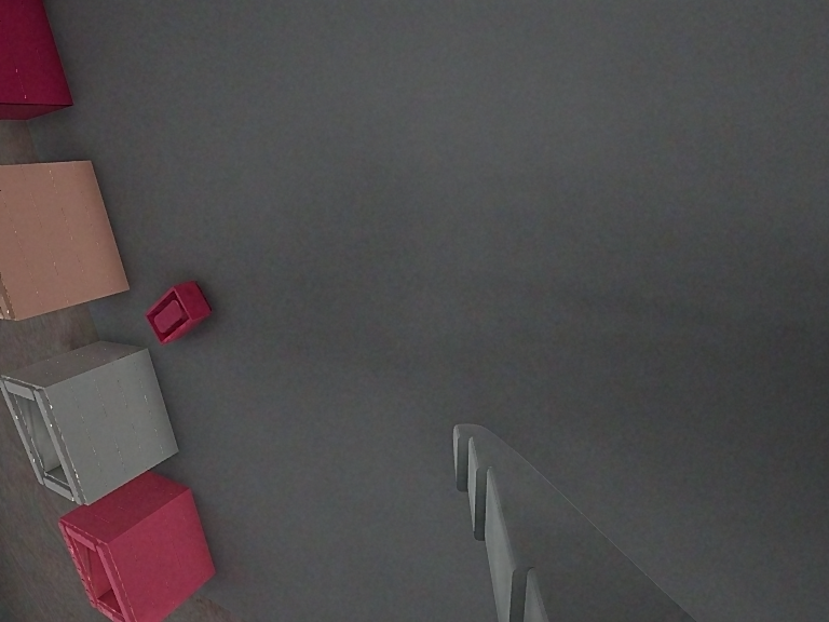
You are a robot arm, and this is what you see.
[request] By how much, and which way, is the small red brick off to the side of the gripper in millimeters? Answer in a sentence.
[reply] The left/right displacement of the small red brick relative to the tool tip is 89 mm left.
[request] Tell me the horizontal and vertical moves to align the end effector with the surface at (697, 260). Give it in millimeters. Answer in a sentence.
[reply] Depth aside, aligning with the surface at (697, 260) needs a move of 71 mm right and 28 mm up.
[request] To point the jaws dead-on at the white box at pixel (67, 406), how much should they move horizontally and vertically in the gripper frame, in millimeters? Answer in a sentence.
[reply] To center the white box at pixel (67, 406) on the tool axis, the gripper moves 149 mm left and 60 mm down.
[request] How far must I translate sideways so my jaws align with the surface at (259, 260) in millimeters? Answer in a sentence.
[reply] Lining my fingers up with the surface at (259, 260) takes a sideways move of 50 mm left.
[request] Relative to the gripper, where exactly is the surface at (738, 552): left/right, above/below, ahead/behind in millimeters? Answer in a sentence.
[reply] For the jaws to reach the surface at (738, 552), they need to travel 91 mm right, 45 mm down and 14 mm forward.
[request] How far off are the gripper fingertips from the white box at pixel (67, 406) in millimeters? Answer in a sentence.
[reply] The white box at pixel (67, 406) sits 195 mm from the gripper's fingertips.
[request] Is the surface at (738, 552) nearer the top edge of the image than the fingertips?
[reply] No.
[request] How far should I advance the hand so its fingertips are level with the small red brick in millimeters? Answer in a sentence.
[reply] Along the gripper's pointing direction, the small red brick lies ahead of the fingertips by 109 mm.
